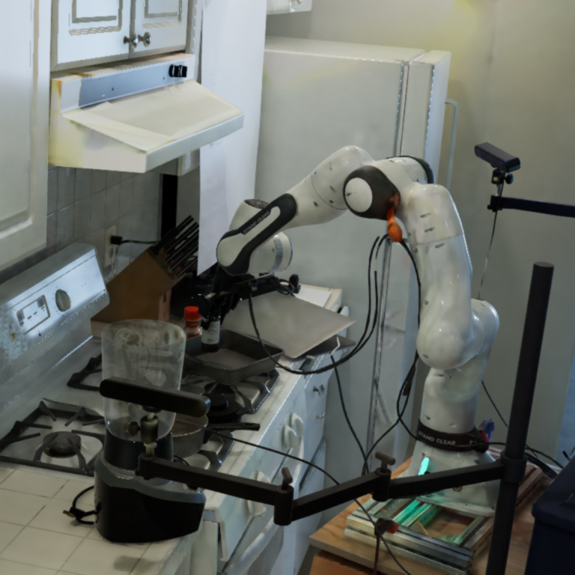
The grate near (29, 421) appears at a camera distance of 2.30 m.
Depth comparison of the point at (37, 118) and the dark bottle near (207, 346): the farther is the dark bottle near (207, 346).
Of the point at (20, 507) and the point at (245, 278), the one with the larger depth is the point at (245, 278).
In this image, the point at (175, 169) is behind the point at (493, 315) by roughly 0.50 m.
